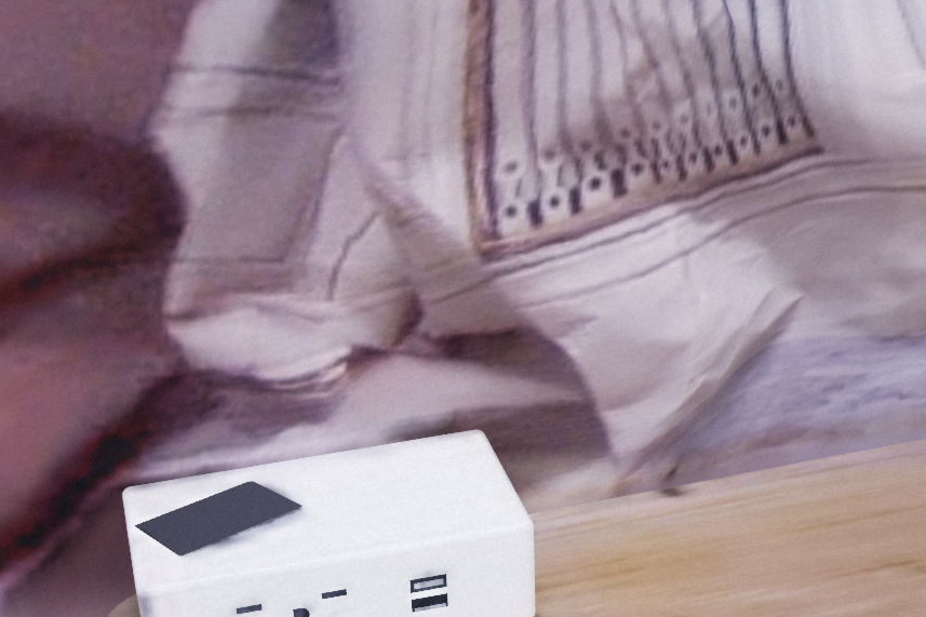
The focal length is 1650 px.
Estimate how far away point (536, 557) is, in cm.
64.4
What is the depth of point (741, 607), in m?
0.609
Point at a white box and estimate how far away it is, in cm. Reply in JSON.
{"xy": [371, 574], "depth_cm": 57.8}
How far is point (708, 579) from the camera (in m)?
0.624
